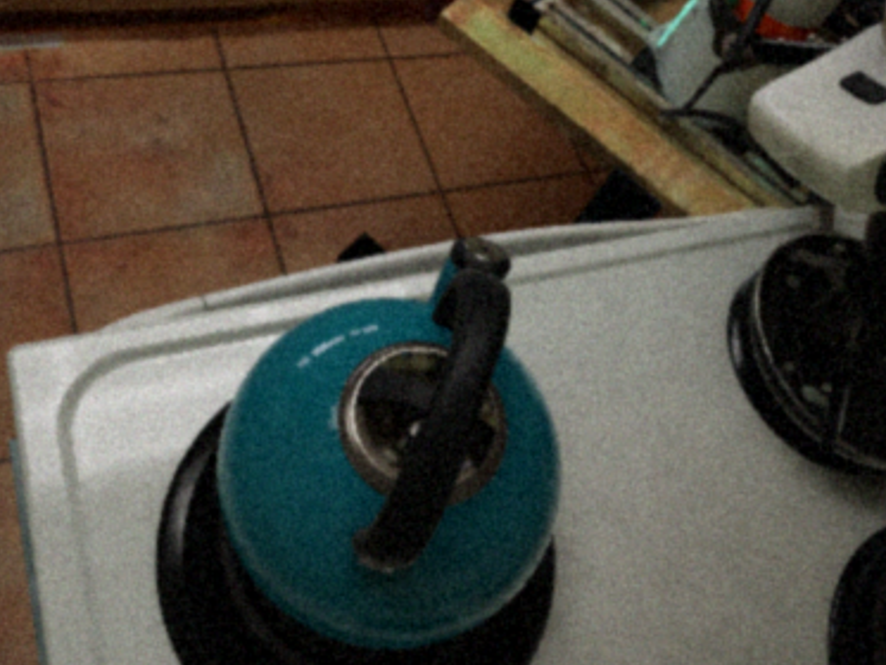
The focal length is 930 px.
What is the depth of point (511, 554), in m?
0.496
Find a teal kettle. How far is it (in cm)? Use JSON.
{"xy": [473, 549], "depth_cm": 48.0}
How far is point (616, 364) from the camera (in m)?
0.703
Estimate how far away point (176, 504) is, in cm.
54.7
